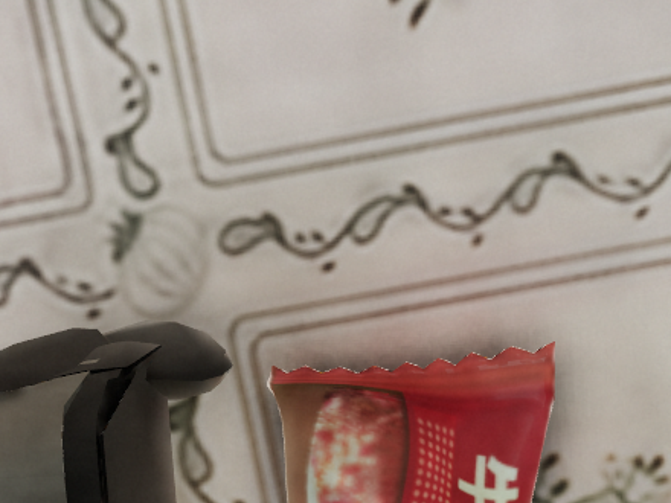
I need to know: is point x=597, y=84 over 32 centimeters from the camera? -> No.
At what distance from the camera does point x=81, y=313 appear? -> 15 centimeters.
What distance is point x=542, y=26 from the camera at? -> 15 centimeters.
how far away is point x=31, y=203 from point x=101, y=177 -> 1 centimeter.
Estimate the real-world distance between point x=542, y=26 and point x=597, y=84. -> 1 centimeter.
